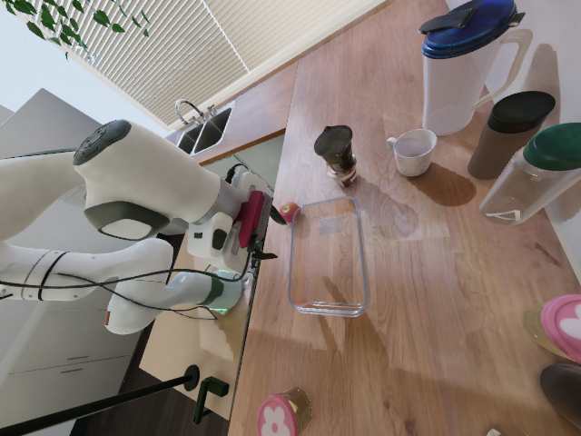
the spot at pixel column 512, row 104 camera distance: 29 centimetres
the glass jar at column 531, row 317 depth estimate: 27 centimetres
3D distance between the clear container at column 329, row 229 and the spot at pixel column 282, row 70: 115 centimetres
